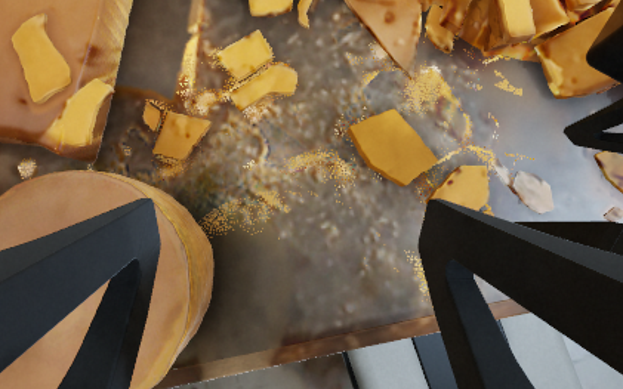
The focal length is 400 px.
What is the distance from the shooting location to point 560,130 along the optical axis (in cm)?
32.1

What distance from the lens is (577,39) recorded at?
0.983ft

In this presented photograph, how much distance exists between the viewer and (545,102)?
32.1 cm

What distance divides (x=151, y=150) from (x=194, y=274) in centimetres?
11.9

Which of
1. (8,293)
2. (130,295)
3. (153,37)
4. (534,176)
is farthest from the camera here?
(534,176)

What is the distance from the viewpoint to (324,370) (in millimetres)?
1074

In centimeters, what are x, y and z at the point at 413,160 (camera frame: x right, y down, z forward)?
(7.2, -2.5, 29.6)

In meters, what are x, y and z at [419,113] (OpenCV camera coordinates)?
(0.080, -0.062, 0.309)

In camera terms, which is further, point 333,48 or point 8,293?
point 333,48

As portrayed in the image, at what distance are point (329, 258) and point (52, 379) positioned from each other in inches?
7.13

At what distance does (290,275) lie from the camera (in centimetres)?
28.7

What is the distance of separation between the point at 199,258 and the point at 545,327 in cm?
95.3

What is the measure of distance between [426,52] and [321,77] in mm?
84

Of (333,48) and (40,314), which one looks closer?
(40,314)

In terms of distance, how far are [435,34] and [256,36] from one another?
5.38 inches

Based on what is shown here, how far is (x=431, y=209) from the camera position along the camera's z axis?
9.2 centimetres

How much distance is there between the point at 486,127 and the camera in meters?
0.314

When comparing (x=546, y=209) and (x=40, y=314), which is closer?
(x=40, y=314)

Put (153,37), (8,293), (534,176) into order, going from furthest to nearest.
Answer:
1. (534,176)
2. (153,37)
3. (8,293)

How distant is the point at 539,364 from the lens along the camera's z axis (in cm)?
93.1

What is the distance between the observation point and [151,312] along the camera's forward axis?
0.646 ft

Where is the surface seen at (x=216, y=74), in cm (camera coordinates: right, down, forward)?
(-7.3, -9.2, 29.4)

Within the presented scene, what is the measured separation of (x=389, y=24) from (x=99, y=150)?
238 mm
